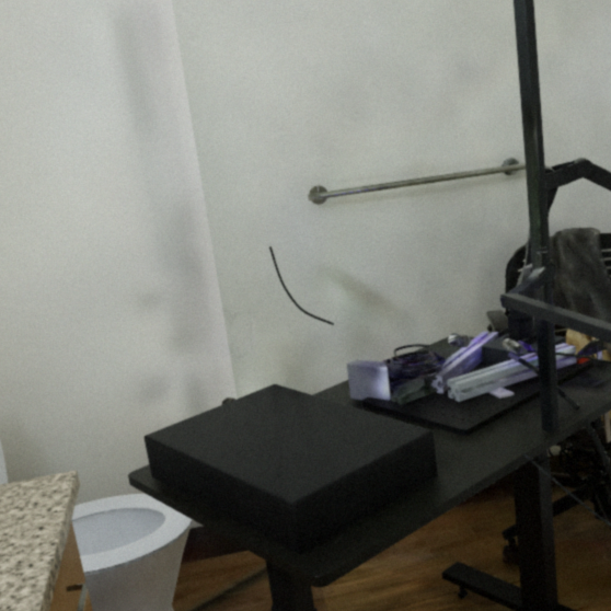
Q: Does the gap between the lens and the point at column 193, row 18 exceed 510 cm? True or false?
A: false
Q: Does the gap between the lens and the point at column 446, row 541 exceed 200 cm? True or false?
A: true
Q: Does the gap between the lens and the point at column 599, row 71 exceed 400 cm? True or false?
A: false
